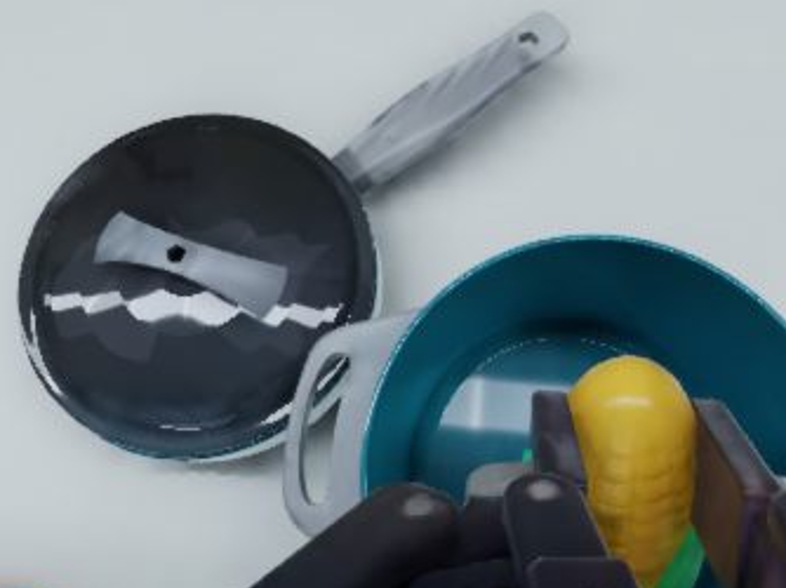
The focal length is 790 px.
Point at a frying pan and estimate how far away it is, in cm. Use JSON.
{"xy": [382, 151], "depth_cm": 27.1}
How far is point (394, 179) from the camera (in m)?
0.293
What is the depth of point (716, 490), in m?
0.136
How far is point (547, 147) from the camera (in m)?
0.296
